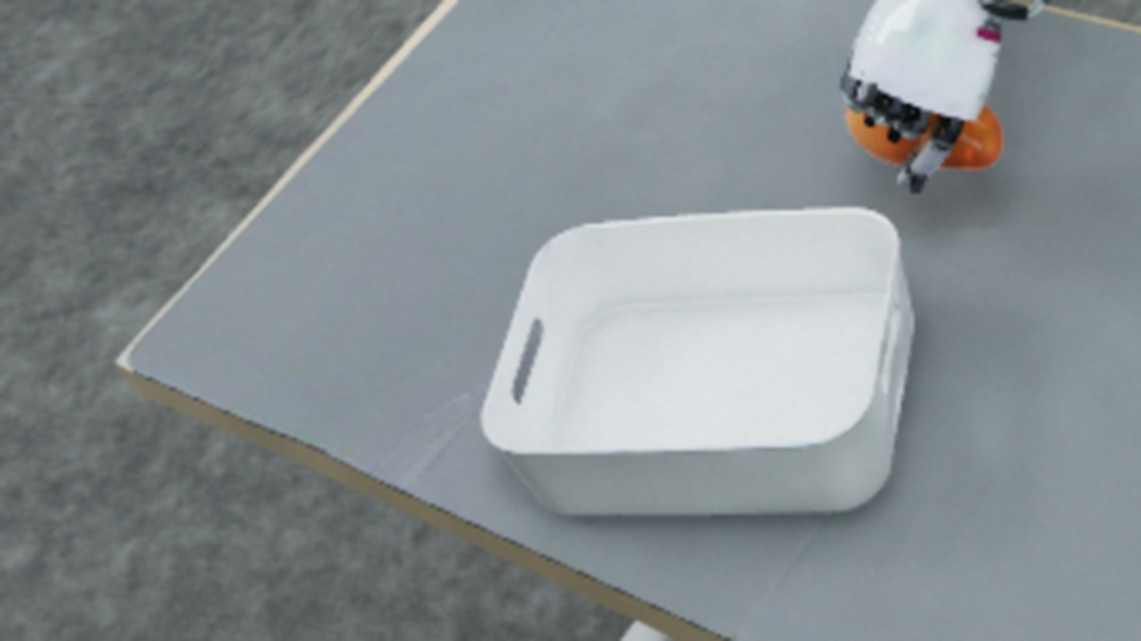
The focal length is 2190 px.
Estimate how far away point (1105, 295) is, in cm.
152.4
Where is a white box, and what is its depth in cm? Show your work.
Location: (762, 385)
Endpoints: (500, 360), (906, 360)
Size in pixels = 906 − 500 = 406 px
True size ≈ 28.5 cm
Distance from the camera = focal length × true size ÷ size in pixels = 2190 × 28.5 ÷ 406 = 153.7 cm
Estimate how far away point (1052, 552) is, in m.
1.39
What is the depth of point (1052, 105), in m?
1.67
